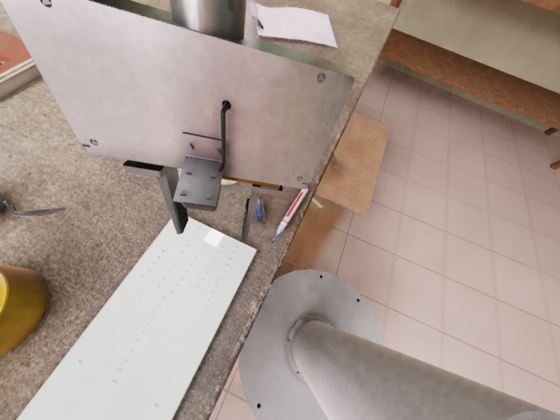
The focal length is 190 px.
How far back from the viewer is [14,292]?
0.209 metres

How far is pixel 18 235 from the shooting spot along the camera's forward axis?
268mm

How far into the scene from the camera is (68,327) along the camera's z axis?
9.12 inches

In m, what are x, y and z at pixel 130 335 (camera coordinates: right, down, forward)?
(-0.181, 0.152, 0.231)

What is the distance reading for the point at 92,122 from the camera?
0.390 feet

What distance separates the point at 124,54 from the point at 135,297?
269 mm

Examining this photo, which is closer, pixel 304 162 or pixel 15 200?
pixel 304 162

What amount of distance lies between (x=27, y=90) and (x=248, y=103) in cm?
57.2

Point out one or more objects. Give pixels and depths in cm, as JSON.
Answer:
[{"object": "white marker", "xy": [305, 191], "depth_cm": 33.7}, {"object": "white paper sheet", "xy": [312, 25], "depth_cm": 60.4}]

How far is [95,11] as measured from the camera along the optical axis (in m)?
0.084

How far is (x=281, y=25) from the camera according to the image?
0.576 meters

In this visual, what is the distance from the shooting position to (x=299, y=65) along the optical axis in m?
0.101

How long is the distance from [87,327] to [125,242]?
0.107m

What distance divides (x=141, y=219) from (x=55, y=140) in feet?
0.760

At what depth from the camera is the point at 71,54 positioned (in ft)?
0.311

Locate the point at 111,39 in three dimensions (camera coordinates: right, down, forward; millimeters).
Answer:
(-81, -82, 91)

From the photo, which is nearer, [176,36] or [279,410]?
[176,36]

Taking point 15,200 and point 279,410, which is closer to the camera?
point 15,200
